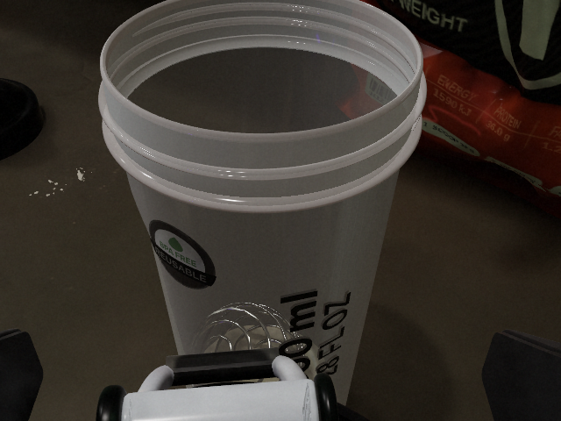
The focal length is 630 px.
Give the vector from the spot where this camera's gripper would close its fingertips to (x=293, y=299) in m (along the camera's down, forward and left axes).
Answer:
(0.003, 0.080, -0.007)

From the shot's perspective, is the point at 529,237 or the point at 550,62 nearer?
the point at 550,62

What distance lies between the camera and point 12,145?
44.8 cm

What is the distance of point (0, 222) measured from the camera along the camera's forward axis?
1.303 feet

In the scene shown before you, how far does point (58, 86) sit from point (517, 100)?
0.362 metres

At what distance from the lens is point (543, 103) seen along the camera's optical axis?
0.351m

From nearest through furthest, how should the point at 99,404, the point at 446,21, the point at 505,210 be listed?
the point at 99,404, the point at 446,21, the point at 505,210

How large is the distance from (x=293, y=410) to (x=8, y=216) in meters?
0.342

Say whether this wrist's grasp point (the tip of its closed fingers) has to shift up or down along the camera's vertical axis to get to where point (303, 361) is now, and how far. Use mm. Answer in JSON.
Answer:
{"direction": "down", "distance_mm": 27}

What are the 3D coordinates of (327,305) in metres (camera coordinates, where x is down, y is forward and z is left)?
(0.029, 0.191, -0.014)

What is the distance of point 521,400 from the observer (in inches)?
3.50

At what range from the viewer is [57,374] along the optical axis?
312 millimetres

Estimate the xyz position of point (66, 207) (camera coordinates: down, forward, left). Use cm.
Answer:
(-0.2, 40.8, 13.9)

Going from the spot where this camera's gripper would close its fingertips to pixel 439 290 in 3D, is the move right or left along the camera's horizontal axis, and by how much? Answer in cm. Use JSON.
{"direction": "right", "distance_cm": 9.3}

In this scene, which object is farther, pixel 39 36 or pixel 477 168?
pixel 39 36

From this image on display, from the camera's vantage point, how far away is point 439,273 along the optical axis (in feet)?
1.204

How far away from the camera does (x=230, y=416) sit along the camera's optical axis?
0.356 ft

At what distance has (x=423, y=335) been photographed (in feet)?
1.091

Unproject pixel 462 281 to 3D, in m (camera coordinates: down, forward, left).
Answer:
(0.041, 0.362, -0.104)

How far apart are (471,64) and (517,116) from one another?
1.78 inches

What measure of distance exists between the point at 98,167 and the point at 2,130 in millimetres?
72

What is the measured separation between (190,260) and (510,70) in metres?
0.271

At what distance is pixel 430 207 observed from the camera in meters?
0.411

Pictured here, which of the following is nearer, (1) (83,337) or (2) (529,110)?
(1) (83,337)

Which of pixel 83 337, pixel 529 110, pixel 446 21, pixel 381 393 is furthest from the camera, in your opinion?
pixel 446 21

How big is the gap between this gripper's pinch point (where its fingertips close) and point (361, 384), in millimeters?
220

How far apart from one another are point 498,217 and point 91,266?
25.4cm
